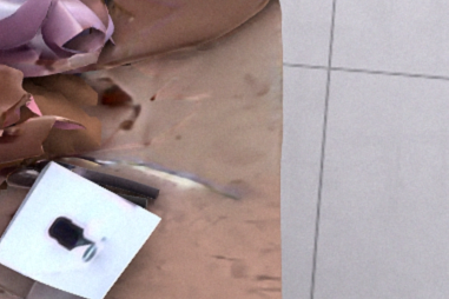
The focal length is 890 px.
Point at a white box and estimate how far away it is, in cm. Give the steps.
Position in the image: (76, 233)
Opposite edges: (14, 216), (116, 278)
Apparent size = sqrt((116 - 14)^2 + (278 - 216)^2) = 119 px
Physical size ≈ 12.1 cm
Depth = focal length * physical size / apparent size = 890 * 12.1 / 119 = 90.5 cm
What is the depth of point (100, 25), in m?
0.968
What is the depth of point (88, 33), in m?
0.981
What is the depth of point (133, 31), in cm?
99.0
